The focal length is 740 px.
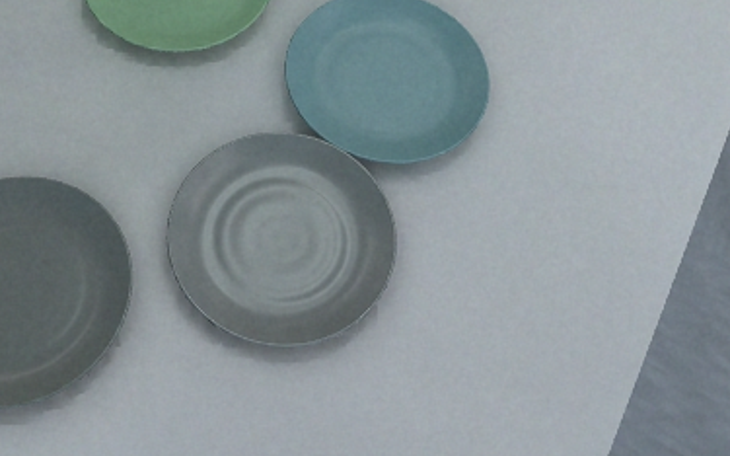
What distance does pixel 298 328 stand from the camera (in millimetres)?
565

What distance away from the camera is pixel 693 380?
145.2 centimetres

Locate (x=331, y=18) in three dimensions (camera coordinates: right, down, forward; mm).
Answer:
(-32, -196, 680)

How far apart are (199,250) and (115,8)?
0.835ft

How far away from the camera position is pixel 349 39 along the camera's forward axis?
26.85 inches

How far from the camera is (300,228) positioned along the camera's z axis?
0.60m

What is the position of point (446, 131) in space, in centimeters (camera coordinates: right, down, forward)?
(6.8, -8.5, 65.6)

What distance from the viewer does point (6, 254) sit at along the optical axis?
21.65 inches

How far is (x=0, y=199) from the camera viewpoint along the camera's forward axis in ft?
1.84

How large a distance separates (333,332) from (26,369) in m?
0.23

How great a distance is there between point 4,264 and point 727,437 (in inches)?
51.05

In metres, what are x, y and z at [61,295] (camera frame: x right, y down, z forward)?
(-0.235, 0.053, 0.546)

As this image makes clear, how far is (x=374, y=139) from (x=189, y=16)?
0.688 feet

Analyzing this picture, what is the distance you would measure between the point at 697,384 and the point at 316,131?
1.10 meters

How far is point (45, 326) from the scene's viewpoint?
0.54 m

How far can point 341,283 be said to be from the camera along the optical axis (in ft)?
1.94

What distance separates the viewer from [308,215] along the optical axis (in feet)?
1.99
